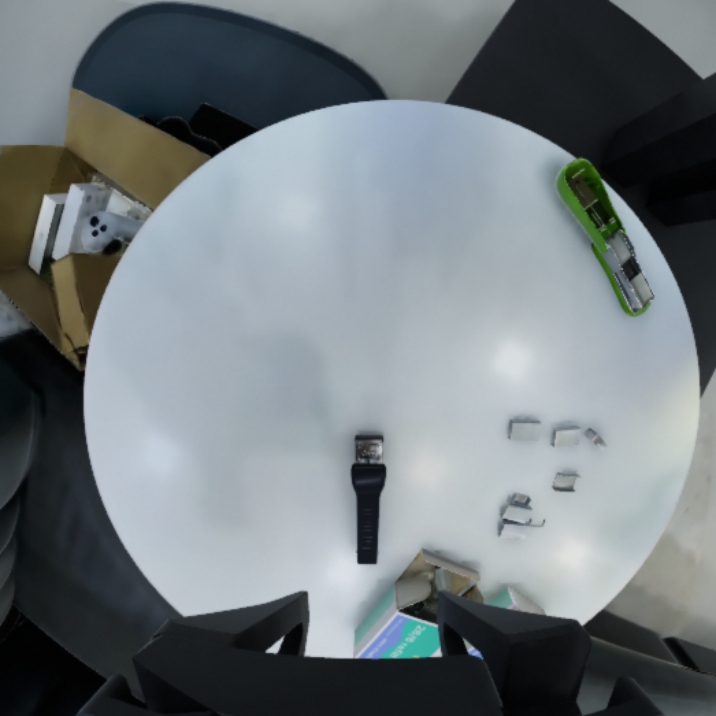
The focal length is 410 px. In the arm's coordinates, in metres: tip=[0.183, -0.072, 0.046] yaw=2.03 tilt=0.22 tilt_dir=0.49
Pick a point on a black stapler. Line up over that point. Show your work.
Black stapler: at (366, 481)
Going straight down, the gripper lands at: (373, 497)
Offset right in the picture ≈ -0.004 m
Offset up in the picture ≈ 0.013 m
Picture right, in the arm's axes = (cos(yaw), sin(yaw)) = (cos(2.03), sin(2.03)) = (-0.443, 0.896)
Picture up, in the arm's axes = (-sin(yaw), cos(yaw)) = (-0.896, -0.443)
Move = offset right × picture right + offset up × picture up = -0.004 × (-0.443, 0.896) + 0.013 × (-0.896, -0.443) = (-0.010, -0.009) m
Target = tip + move = (0.183, -0.072) + (-0.010, -0.009) = (0.173, -0.081) m
Length of the move = √((-0.010)² + (-0.009)²) = 0.013 m
Lined up before moving (within 0.02 m)? 0.013 < 0.02, so yes
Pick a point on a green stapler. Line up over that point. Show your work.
Green stapler: at (614, 238)
Going straight down, the gripper lands at: (373, 497)
Offset right in the picture ≈ 0.151 m
Offset up in the picture ≈ 0.155 m
Picture right, in the arm's axes = (cos(yaw), sin(yaw)) = (cos(2.03), sin(2.03)) = (-0.443, 0.896)
Picture up, in the arm's axes = (-sin(yaw), cos(yaw)) = (-0.896, -0.443)
Move = offset right × picture right + offset up × picture up = 0.151 × (-0.443, 0.896) + 0.155 × (-0.896, -0.443) = (-0.206, 0.067) m
Target = tip + move = (0.183, -0.072) + (-0.206, 0.067) = (-0.023, -0.005) m
Length of the move = √((-0.206)² + 0.067²) = 0.217 m
Lined up before moving (within 0.02 m)? 0.217 ≥ 0.02, so no
